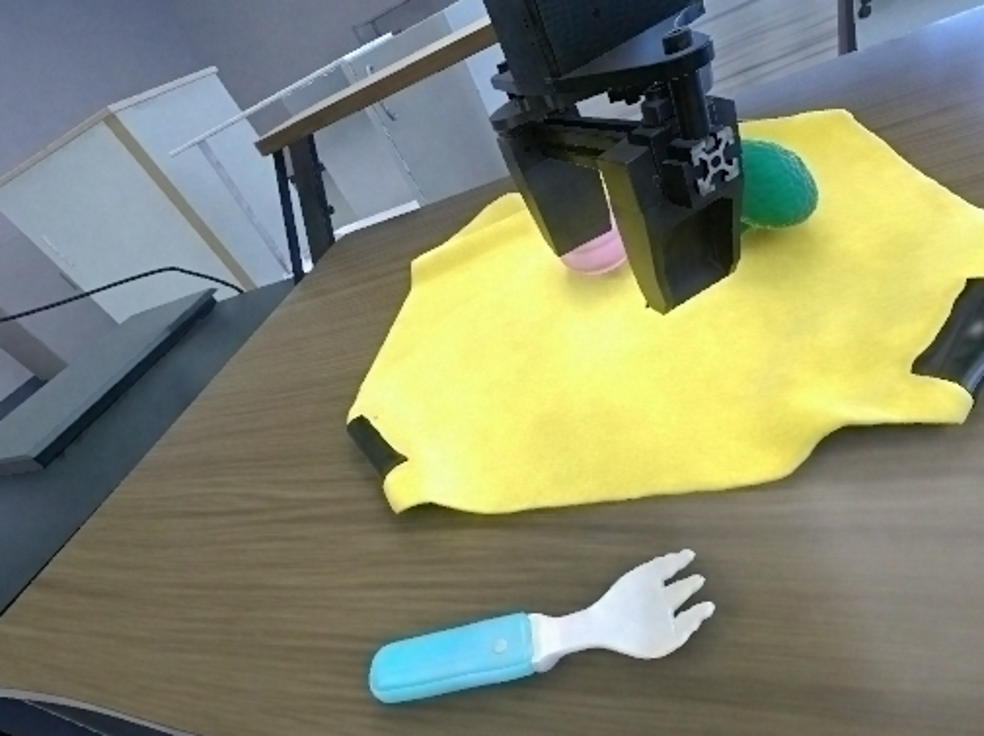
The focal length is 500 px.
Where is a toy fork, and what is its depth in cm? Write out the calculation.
Position in the image: (511, 653)
Edges: (378, 697), (689, 597)
Span in pixels = sqrt((689 - 378)^2 + (697 - 597)^2) = 327 px
Physical span ≈ 9.1 cm
Depth = focal length * physical span / span in pixels = 500 * 9.1 / 327 = 13.9 cm
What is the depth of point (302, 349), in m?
0.38
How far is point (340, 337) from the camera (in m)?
0.36
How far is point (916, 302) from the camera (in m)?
0.17
